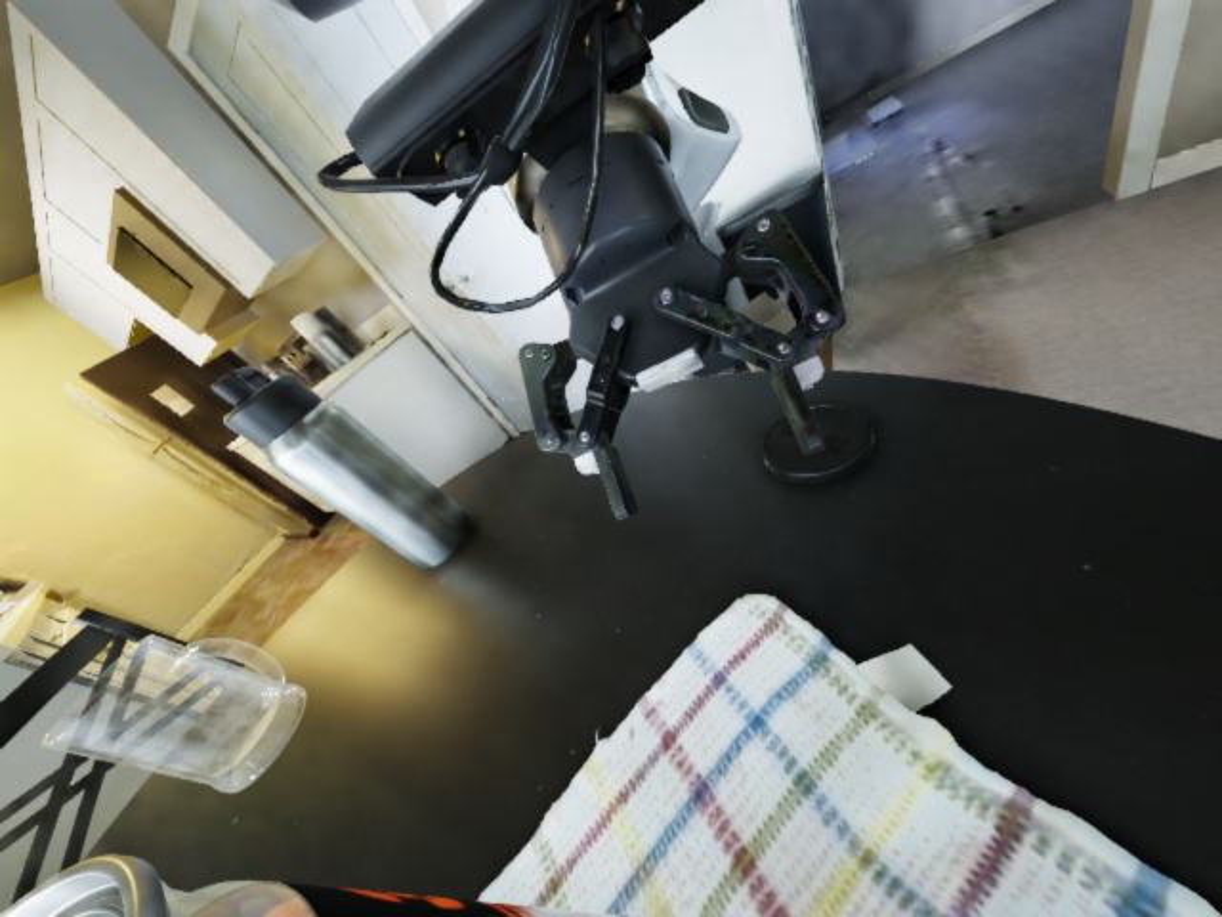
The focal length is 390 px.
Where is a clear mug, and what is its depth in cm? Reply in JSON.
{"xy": [146, 721], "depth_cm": 32.9}
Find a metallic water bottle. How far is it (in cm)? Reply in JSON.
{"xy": [417, 516], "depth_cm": 44.9}
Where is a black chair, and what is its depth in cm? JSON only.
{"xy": [33, 686], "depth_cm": 73.3}
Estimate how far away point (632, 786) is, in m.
0.212
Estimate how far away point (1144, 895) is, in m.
0.121
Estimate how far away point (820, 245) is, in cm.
143.1
